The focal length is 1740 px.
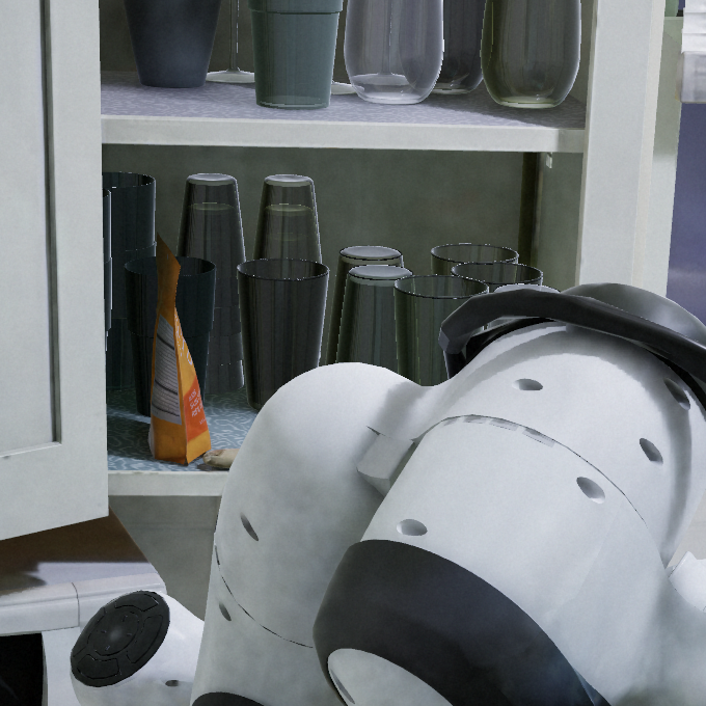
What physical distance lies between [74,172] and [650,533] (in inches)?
31.54

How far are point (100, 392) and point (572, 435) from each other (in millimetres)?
818

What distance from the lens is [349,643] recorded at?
628 mm

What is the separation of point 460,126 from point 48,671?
22.62 inches

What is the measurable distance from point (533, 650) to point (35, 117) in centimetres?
83.3

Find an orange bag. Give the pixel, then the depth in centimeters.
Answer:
(175,365), 148.1 centimeters

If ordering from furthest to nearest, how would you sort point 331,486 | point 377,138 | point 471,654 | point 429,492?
point 377,138
point 331,486
point 429,492
point 471,654

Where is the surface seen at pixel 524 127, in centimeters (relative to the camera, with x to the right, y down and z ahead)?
(14.2, -18.7, 143.8)

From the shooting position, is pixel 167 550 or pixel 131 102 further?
pixel 167 550

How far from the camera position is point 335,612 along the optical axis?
0.635 meters

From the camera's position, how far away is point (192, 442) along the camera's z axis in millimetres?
1512

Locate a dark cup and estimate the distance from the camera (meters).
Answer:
[163,15], 1.549 meters

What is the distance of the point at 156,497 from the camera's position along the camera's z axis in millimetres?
1804

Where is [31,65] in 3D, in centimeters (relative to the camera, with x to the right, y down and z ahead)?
(-24.4, -21.8, 132.3)

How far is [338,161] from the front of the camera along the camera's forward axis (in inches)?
68.74

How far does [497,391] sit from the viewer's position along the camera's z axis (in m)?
0.674

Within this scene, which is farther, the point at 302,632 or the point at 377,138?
the point at 377,138

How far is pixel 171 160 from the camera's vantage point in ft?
5.680

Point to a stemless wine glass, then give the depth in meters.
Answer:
(528, 28), 1.486 meters

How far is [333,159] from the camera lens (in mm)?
1745

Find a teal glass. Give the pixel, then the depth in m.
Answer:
(283,18), 1.442 m
